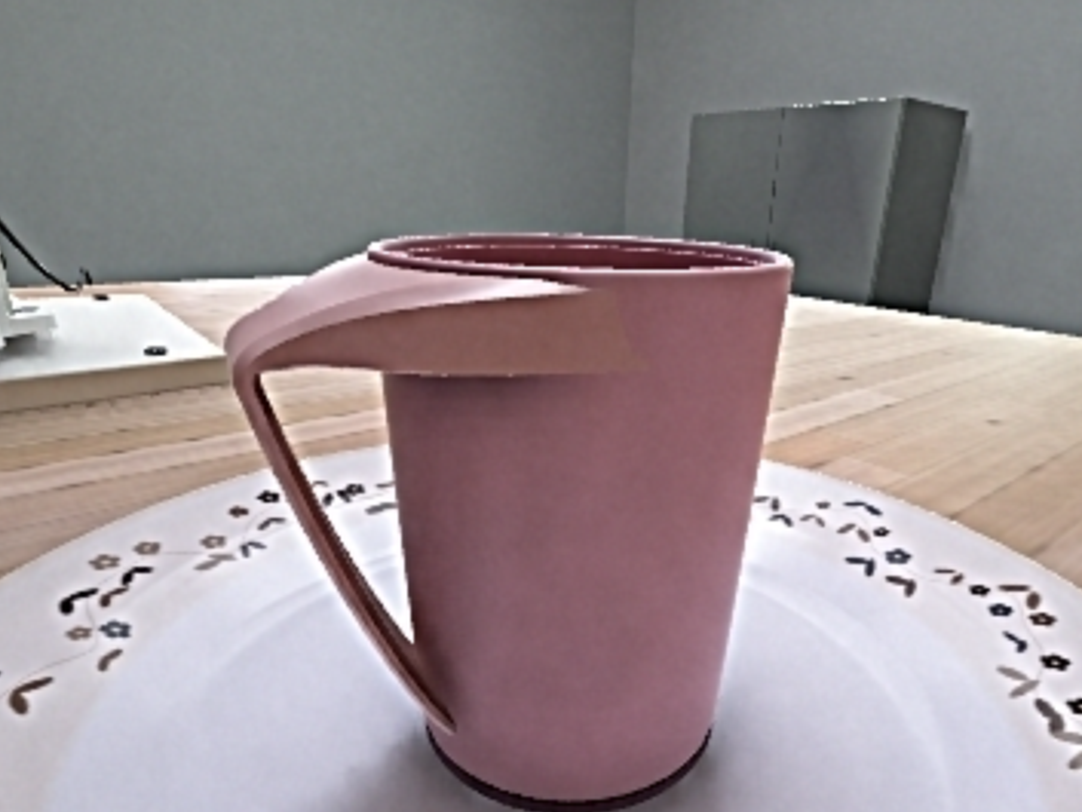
> How far does the pink mug at (516, 409) lie from the point of view of this shot?
10.1 cm
> What is the longest measurement of the pink mug at (516, 409)?
11.0 cm
> Looking at the picture, what's the actual width of the pink mug at (516, 409)?
7.8 cm
